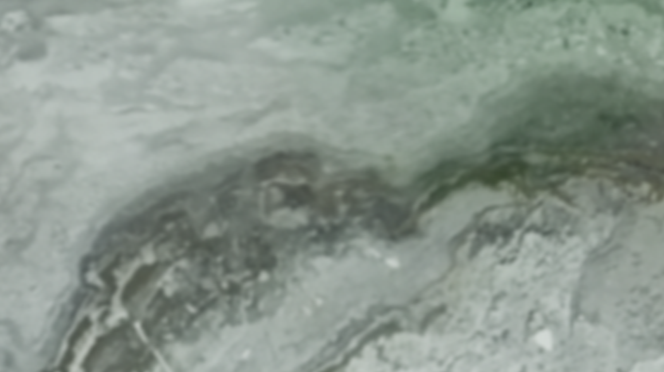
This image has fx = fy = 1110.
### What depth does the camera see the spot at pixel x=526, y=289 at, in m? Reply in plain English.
The distance between the lens and the spot at pixel x=526, y=289 is 0.324m.

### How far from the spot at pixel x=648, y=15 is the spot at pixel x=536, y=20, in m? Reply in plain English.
The 3D distance between the spot at pixel x=536, y=20 and the spot at pixel x=648, y=15 comes to 0.035m.

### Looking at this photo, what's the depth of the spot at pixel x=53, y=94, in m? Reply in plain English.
Relative to the camera, the spot at pixel x=53, y=94 sits at a depth of 0.341m.

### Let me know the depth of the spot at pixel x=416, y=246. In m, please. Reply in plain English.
From the viewpoint of this photo, the spot at pixel x=416, y=246 is 0.328m away.

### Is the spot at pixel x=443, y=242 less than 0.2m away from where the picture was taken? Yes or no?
No

